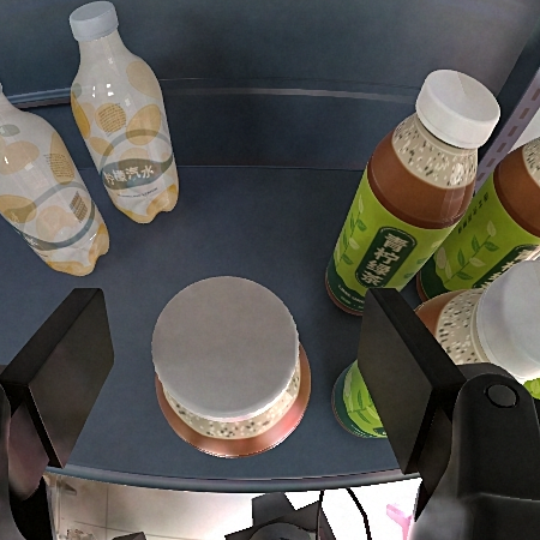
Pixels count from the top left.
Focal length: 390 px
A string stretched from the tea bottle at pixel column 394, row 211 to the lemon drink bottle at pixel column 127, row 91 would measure 18 centimetres.
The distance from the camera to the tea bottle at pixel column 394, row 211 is 19 centimetres.
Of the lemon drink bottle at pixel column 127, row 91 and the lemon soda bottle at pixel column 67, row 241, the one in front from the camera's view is the lemon drink bottle.
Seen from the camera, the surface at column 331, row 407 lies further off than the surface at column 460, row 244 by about 4 centimetres.
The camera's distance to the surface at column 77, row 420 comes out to 7 centimetres.
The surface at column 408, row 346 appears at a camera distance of 6 centimetres.
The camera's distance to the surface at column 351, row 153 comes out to 39 centimetres.
